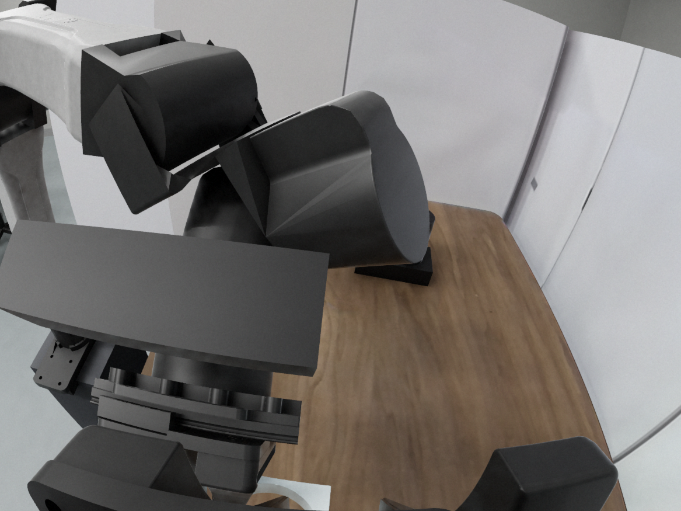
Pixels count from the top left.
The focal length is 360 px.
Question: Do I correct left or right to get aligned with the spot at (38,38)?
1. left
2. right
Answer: 1. left

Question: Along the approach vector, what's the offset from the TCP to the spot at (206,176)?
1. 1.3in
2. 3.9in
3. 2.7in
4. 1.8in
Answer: 3. 2.7in

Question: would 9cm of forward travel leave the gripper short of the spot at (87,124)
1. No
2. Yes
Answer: 1. No

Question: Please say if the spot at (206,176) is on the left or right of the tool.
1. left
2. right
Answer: 1. left

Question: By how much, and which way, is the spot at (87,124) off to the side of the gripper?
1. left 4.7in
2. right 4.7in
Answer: 1. left 4.7in

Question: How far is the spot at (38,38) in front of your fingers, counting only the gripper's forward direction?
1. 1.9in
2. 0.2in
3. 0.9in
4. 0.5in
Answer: 1. 1.9in

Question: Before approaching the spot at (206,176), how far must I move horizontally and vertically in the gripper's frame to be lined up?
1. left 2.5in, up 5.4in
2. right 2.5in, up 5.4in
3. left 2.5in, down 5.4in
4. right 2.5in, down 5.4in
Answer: 1. left 2.5in, up 5.4in

